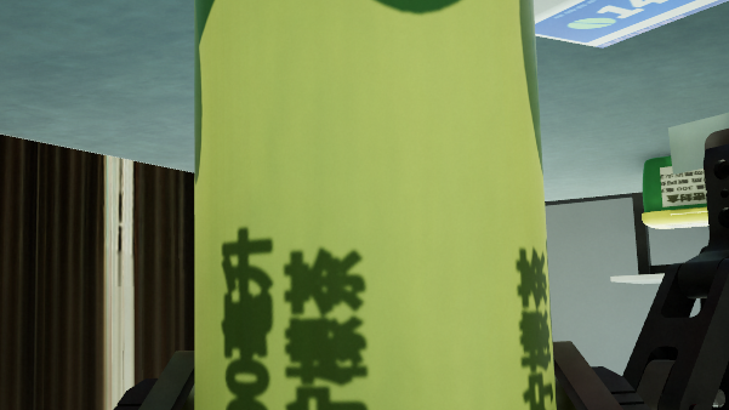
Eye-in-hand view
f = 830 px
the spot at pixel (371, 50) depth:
11.6 centimeters
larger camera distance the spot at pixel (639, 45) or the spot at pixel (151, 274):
The spot at pixel (151, 274)
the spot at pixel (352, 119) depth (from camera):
11.4 centimeters
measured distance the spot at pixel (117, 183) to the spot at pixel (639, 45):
114.9 centimeters
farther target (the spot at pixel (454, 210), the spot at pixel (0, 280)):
The spot at pixel (0, 280)
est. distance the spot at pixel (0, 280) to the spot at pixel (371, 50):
117.1 centimeters
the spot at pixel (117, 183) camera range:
145.6 centimeters
